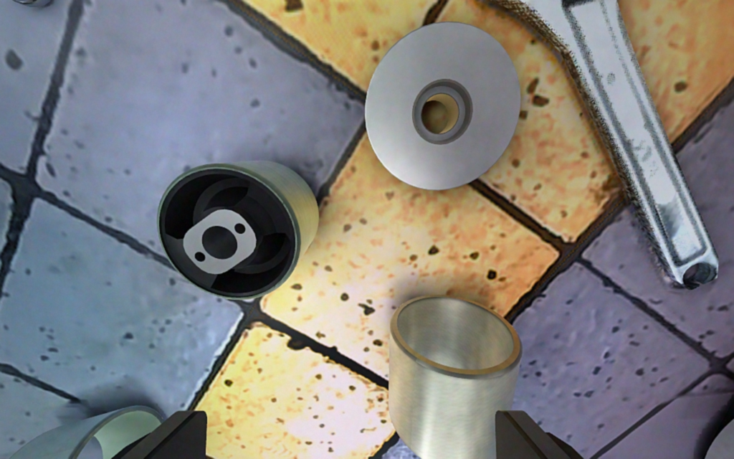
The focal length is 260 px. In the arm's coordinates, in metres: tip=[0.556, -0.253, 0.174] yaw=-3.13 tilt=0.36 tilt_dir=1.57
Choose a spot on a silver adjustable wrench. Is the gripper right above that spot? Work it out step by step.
Silver adjustable wrench: at (678, 219)
Going straight down, the gripper lands at: (360, 281)
Gap right in the image ≈ 0.188 m
Gap up in the image ≈ 0.046 m
Image right, in the arm's axes = (cos(yaw), sin(yaw)) = (cos(-3.13), sin(-3.13)) = (-1.000, -0.012)
Image up, in the arm's axes = (-sin(yaw), cos(yaw)) = (0.012, -1.000)
Move = gap right × image right + gap up × image up = 0.188 × (-1.000, -0.012) + 0.046 × (0.012, -1.000) = (-0.187, -0.048) m
New position = tip + move = (0.556, -0.253) + (-0.187, -0.048) = (0.369, -0.301) m
Length of the move = √((-0.187)² + (-0.048)²) = 0.193 m
Lined up (within 0.02 m)? 0.193 ≥ 0.02, so no
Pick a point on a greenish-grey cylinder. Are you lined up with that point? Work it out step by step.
Greenish-grey cylinder: at (221, 232)
Going straight down, the gripper lands at: (360, 281)
Gap right in the image ≈ -0.063 m
Gap up in the image ≈ 0.049 m
Image right, in the arm's axes = (cos(yaw), sin(yaw)) = (cos(-3.13), sin(-3.13)) = (-1.000, -0.012)
Image up, in the arm's axes = (-sin(yaw), cos(yaw)) = (0.012, -1.000)
Move = gap right × image right + gap up × image up = -0.063 × (-1.000, -0.012) + 0.049 × (0.012, -1.000) = (0.064, -0.048) m
New position = tip + move = (0.556, -0.253) + (0.064, -0.048) = (0.620, -0.301) m
Length of the move = √(0.064² + (-0.048)²) = 0.080 m
Lined up (within 0.02 m)? 0.080 ≥ 0.02, so no
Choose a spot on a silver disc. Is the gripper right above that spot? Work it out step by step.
Silver disc: at (442, 54)
Going straight down, the gripper lands at: (360, 281)
Gap right in the image ≈ 0.038 m
Gap up in the image ≈ 0.127 m
Image right, in the arm's axes = (cos(yaw), sin(yaw)) = (cos(-3.13), sin(-3.13)) = (-1.000, -0.012)
Image up, in the arm's axes = (-sin(yaw), cos(yaw)) = (0.012, -1.000)
Move = gap right × image right + gap up × image up = 0.038 × (-1.000, -0.012) + 0.127 × (0.012, -1.000) = (-0.036, -0.127) m
New position = tip + move = (0.556, -0.253) + (-0.036, -0.127) = (0.520, -0.380) m
Length of the move = √((-0.036)² + (-0.127)²) = 0.132 m
Lined up (within 0.02 m)? 0.132 ≥ 0.02, so no
